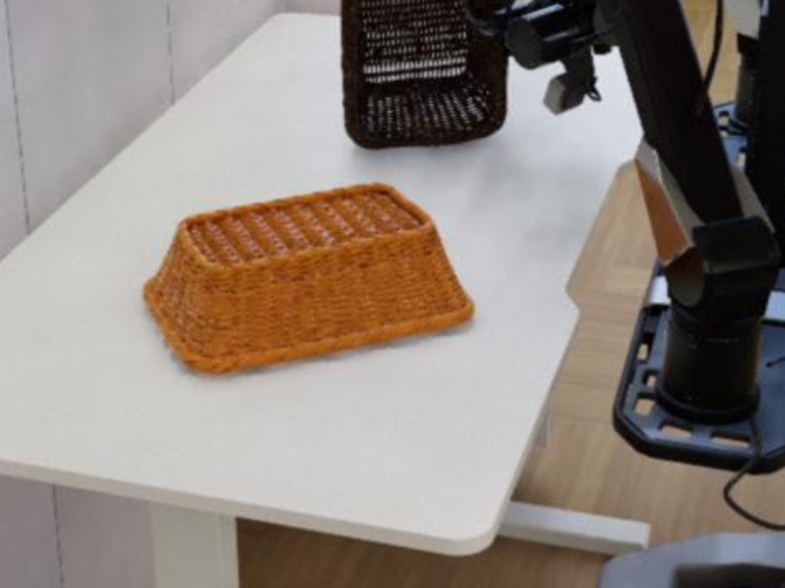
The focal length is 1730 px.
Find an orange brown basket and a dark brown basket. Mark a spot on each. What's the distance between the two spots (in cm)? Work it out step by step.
Orange brown basket: at (287, 234), depth ~ 166.5 cm
Dark brown basket: at (479, 53), depth ~ 208.7 cm
Gap across the image ~ 31.2 cm
Depth gap = 208.7 - 166.5 = 42.2 cm
Distance = sqrt(gap across the image**2 + depth gap**2) = sqrt(31.2**2 + 42.2**2) = 52.5 cm
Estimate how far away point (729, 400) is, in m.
1.47
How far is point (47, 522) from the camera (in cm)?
202.4
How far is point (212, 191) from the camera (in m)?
1.97
